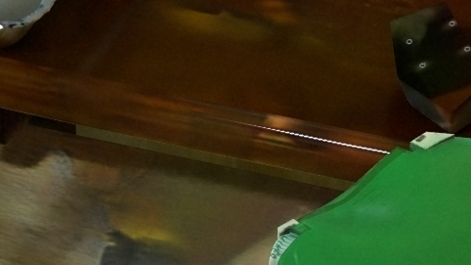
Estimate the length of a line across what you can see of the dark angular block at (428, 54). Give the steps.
Actual span: about 9.9 cm
Edges: (406, 15), (468, 124)
Span in the image = sqrt((468 - 406)^2 + (124 - 15)^2) = 125 px
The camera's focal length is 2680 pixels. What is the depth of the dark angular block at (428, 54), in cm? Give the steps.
Depth = focal length * actual span / span in the image = 2680 * 9.9 / 125 = 212.3 cm
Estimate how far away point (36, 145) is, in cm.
222.6
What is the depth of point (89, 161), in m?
2.212
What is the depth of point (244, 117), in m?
2.027
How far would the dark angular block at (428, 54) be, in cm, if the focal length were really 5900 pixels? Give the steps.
Depth = focal length * actual span / span in the image = 5900 * 9.9 / 125 = 467.3 cm
